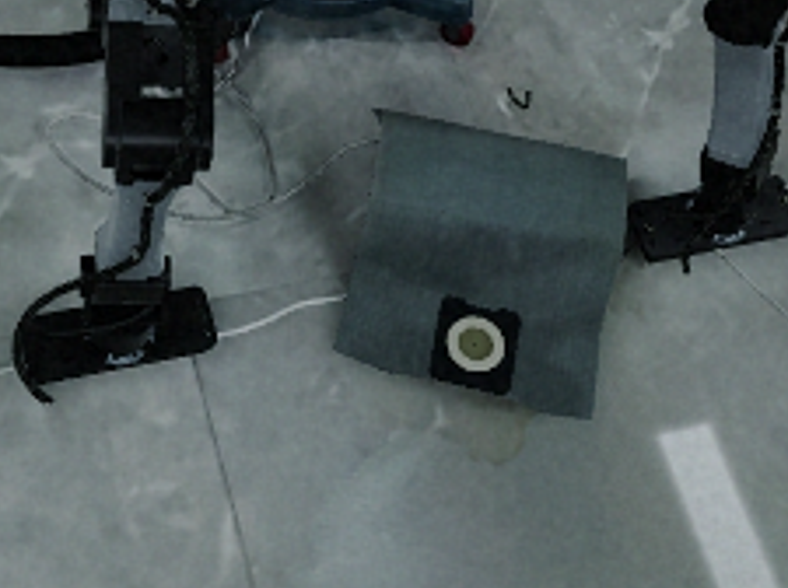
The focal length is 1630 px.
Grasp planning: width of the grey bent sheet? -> 0.9 feet
